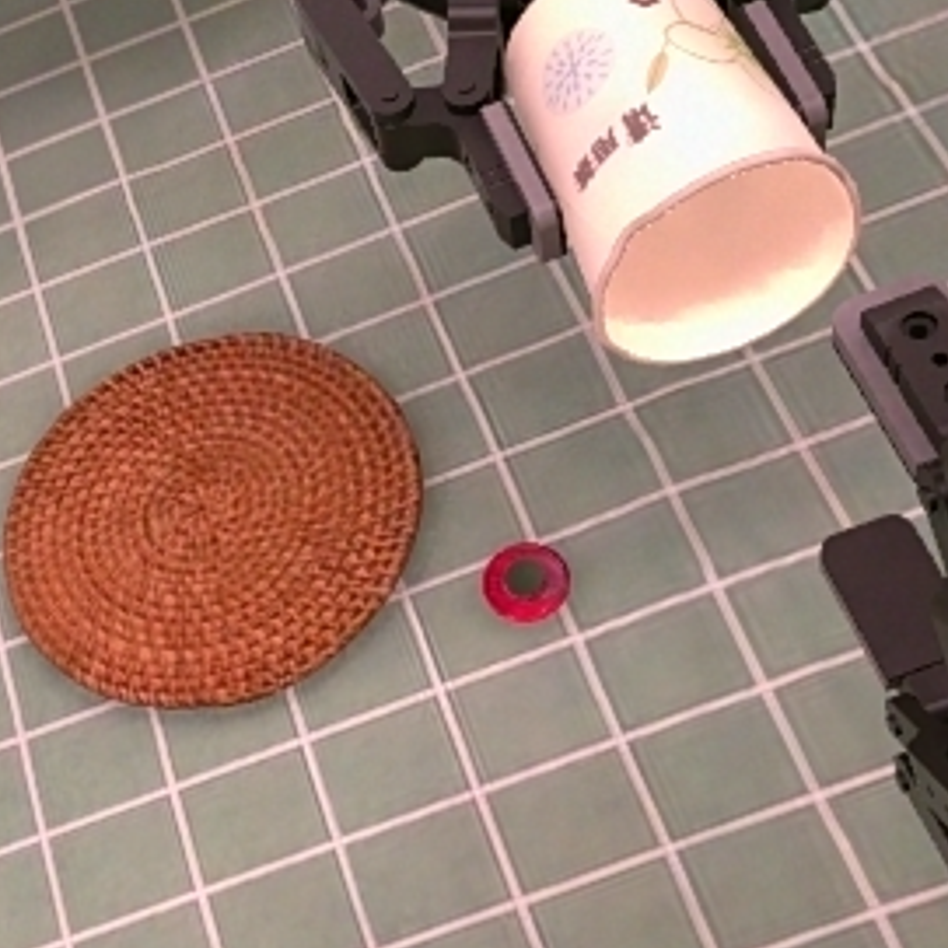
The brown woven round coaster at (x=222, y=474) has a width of six inches.
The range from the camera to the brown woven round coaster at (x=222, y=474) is twenty-six inches.
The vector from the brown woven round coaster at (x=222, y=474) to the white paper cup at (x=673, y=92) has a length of eleven inches.
